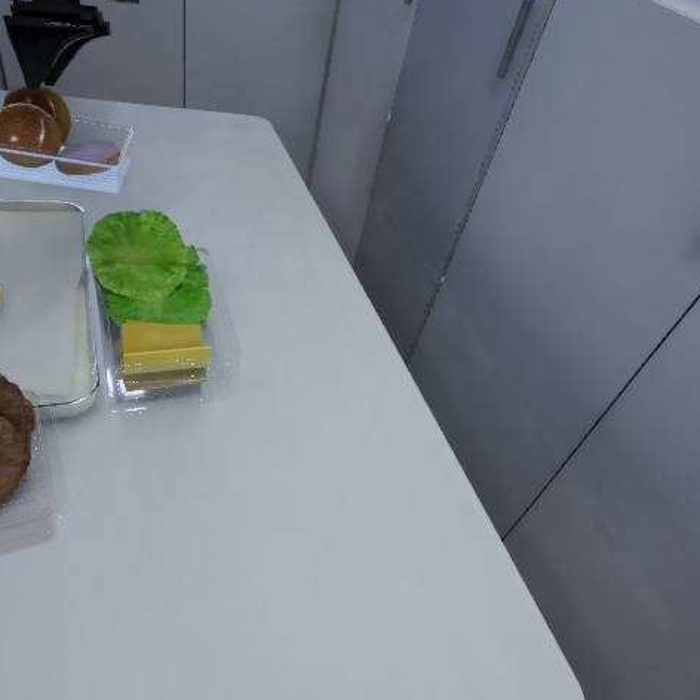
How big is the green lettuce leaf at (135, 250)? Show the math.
True span ~ 9.9 cm
Opposite edges: (131, 210), (141, 300)
Span in the image = sqrt((141 - 131)**2 + (300 - 210)**2) = 91 px
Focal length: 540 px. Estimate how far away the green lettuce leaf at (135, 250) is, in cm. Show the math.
Depth = focal length * true span / span in the image = 540 * 9.9 / 91 = 58.7 cm
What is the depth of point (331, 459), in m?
0.583
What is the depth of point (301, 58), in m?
1.451
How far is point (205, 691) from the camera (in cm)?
40.6
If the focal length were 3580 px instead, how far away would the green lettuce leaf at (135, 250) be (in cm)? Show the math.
Depth = focal length * true span / span in the image = 3580 * 9.9 / 91 = 389.5 cm
